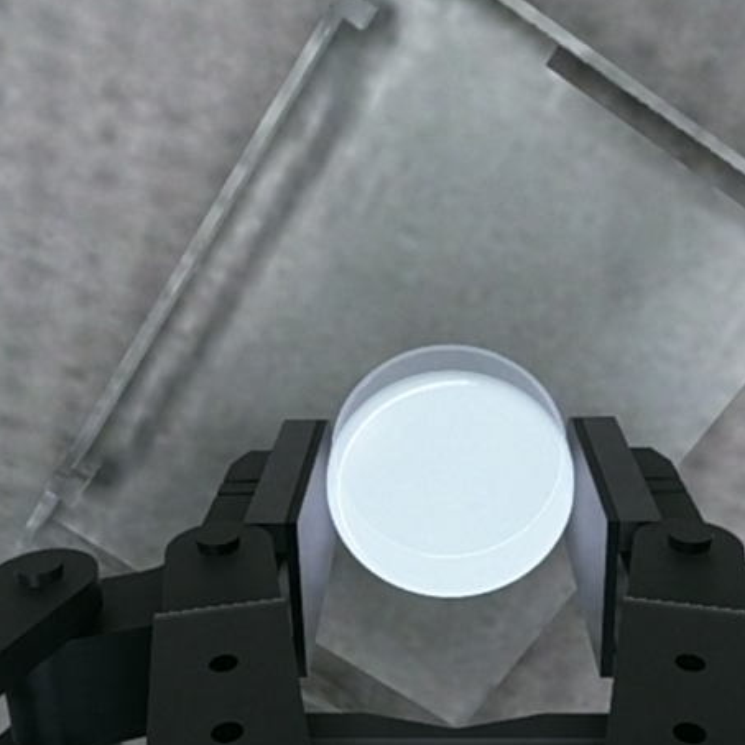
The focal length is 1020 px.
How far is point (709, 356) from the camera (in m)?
0.196
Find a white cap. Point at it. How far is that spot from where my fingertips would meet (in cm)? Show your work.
Where the fingertips would meet: pixel (449, 491), depth ≈ 15.4 cm
White cap: pixel (434, 438), depth ≈ 14.7 cm
Ahead = object depth - fingertip depth = 14.7 - 15.4 = -0.7 cm
Right of the fingertips ≈ -0.2 cm
Down from the fingertips ≈ -0.8 cm
Total distance = sqrt(ahead^2 + right^2 + down^2) = sqrt((-0.7)^2 + (-0.2)^2 + (-0.8)^2) = 1.1 cm
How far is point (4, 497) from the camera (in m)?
0.215
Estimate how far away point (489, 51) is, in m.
0.179
